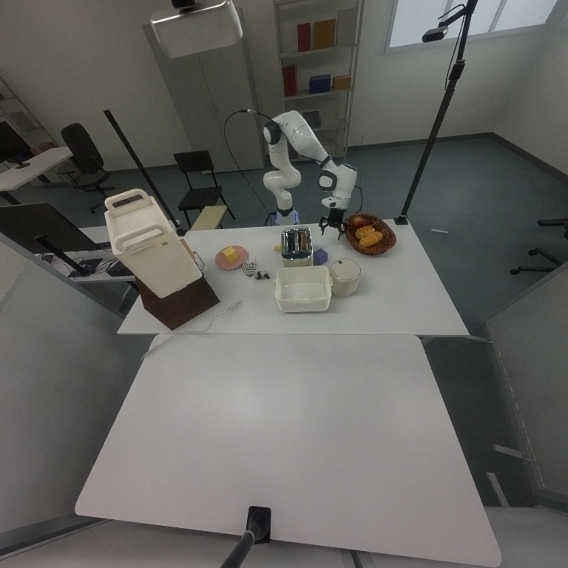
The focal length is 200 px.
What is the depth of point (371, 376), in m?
0.765
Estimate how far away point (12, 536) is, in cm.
63.2
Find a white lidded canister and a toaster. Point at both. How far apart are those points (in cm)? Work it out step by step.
White lidded canister: pixel (342, 274), depth ≈ 90.5 cm
Toaster: pixel (294, 257), depth ≈ 94.3 cm
Gap across the image ≈ 22.8 cm
Depth gap = 94.3 − 90.5 = 3.8 cm
Total distance = √(gap across the image² + depth gap²) = √(22.8² + 3.8²) = 23.1 cm
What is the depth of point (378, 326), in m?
0.884
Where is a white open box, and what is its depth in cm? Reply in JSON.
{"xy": [308, 285], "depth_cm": 105.5}
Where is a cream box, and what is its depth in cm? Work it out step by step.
Location: (145, 234)
Edge pixels: (112, 196), (180, 289)
Apparent size = √((180 − 112)² + (289 − 196)²) = 115 px
Physical size ≈ 45.1 cm
Depth = focal length × physical size ÷ apparent size = 200 × 45.1 ÷ 115 = 78.4 cm
